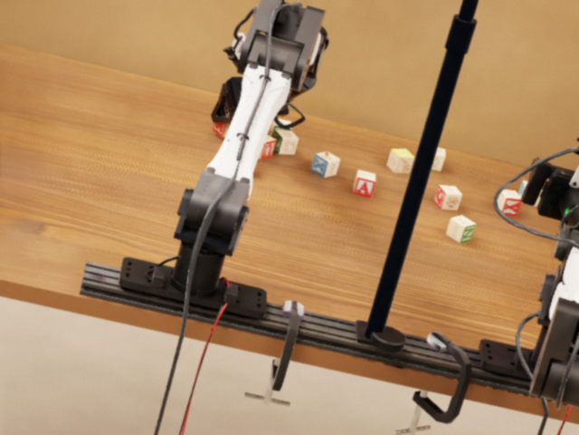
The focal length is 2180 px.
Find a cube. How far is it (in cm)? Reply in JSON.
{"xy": [362, 187], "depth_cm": 339.8}
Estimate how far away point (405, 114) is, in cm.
364.8
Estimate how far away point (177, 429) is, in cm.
408.6
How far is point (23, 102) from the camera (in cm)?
339.7
